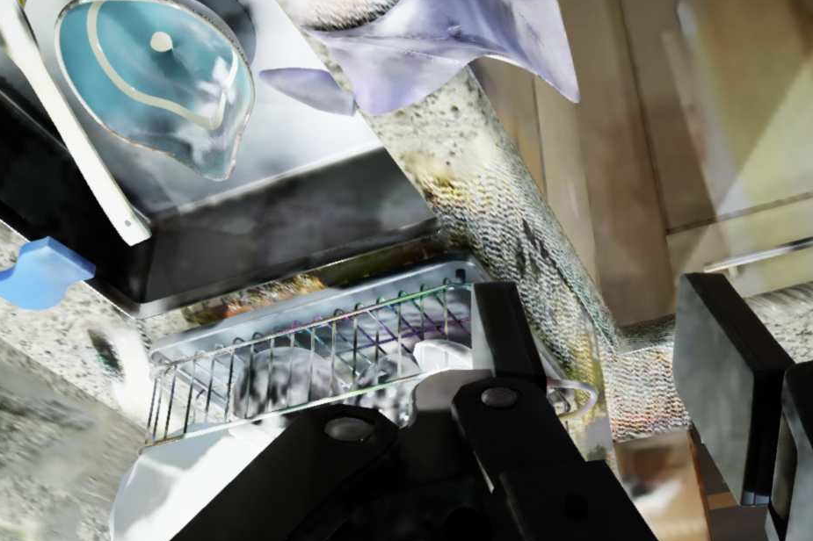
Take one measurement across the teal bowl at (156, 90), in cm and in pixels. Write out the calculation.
Physical size ≈ 17.8 cm
Edge pixels: (55, 23), (251, 111)
Size in pixels = sqrt((251 - 55)^2 + (111 - 23)^2) = 215 px
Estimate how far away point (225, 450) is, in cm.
108.3
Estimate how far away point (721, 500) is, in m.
1.237
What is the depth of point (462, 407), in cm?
12.2
